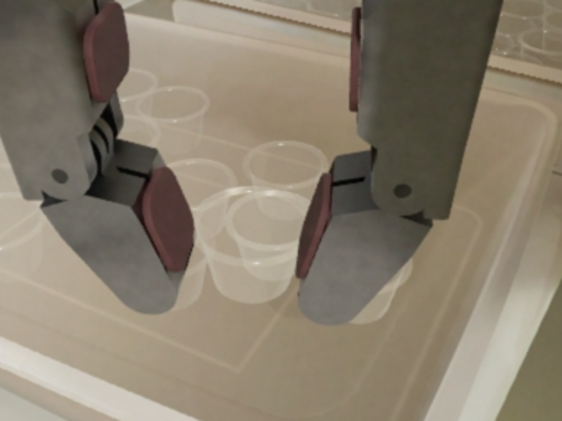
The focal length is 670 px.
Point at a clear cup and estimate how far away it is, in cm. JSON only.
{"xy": [241, 238], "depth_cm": 27.0}
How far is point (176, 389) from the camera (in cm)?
27.5
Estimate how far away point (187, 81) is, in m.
0.435
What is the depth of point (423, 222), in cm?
19.6
